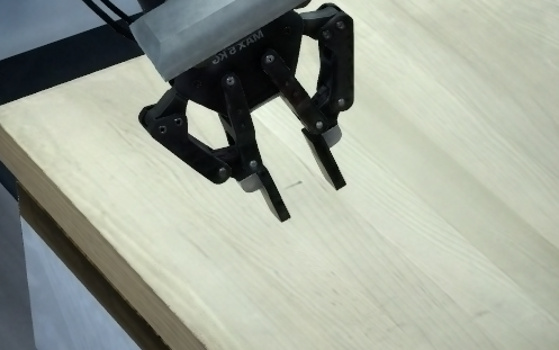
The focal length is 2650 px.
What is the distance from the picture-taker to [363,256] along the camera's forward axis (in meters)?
1.689

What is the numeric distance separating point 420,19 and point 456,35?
0.033m

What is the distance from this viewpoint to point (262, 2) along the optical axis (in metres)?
1.419

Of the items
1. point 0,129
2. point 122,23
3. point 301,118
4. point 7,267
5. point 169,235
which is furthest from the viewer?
point 122,23

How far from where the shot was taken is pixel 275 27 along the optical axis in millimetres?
1526

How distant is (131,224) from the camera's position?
1.724 m

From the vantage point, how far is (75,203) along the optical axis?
1745mm

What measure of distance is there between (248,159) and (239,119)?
1.08 inches

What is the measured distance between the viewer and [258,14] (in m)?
1.418

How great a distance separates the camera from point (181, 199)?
1744mm

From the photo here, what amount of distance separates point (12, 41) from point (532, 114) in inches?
61.81

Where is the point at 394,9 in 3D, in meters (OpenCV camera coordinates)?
(0.083, -0.120, 1.921)

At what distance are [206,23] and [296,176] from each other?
36.0 centimetres

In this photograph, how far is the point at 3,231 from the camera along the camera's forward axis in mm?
3138

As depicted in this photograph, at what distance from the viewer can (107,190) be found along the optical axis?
1.754 meters

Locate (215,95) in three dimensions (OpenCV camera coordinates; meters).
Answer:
(-0.037, -0.046, 1.528)

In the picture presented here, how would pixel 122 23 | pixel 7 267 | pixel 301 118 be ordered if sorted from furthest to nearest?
pixel 122 23
pixel 7 267
pixel 301 118

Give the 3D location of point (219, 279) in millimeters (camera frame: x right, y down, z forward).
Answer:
(-38, 66, 1674)

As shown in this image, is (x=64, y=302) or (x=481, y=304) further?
(x=64, y=302)

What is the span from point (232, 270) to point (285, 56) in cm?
19.8

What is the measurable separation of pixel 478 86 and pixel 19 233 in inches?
54.15

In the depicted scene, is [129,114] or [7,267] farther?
[7,267]
